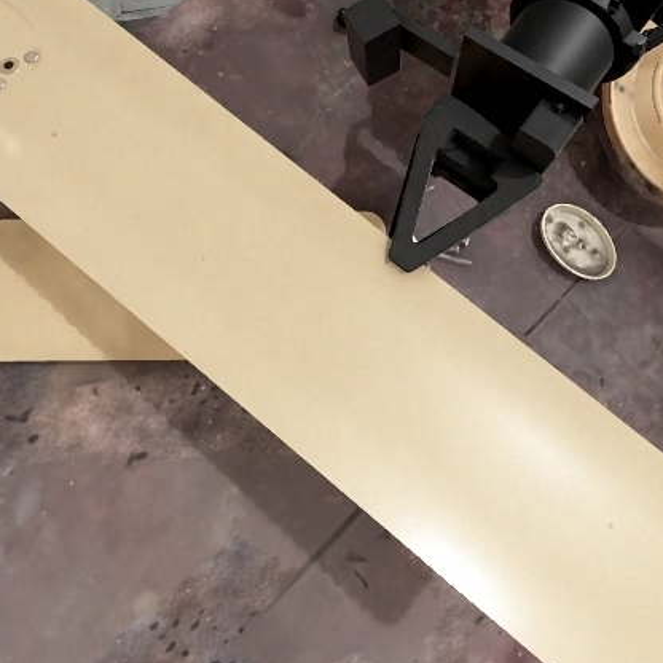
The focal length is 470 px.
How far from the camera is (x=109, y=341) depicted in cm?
39.4

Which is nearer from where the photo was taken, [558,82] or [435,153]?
[558,82]

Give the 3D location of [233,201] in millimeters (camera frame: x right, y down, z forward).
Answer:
(-55, -73, 260)

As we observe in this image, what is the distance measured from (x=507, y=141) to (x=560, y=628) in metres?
0.220

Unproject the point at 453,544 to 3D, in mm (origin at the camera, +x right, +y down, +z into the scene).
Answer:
(55, 94, 225)

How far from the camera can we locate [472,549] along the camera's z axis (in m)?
0.225

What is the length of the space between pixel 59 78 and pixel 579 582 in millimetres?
387

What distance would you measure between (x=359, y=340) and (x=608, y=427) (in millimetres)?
126

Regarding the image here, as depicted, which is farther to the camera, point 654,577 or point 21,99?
point 21,99

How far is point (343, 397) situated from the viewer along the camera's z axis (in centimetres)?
24.0

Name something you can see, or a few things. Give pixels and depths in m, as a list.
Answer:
- round cream cap (584, 238): 0.455 m
- beige fan blade (58, 142): 0.271 m

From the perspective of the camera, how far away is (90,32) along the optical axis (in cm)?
28.1

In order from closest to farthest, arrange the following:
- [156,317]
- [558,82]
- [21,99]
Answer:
[558,82] < [156,317] < [21,99]

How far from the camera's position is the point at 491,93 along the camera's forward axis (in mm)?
222

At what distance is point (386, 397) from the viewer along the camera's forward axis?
239 mm

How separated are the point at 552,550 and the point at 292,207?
0.684ft

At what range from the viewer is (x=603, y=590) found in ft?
0.726

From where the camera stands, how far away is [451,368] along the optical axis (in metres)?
0.240
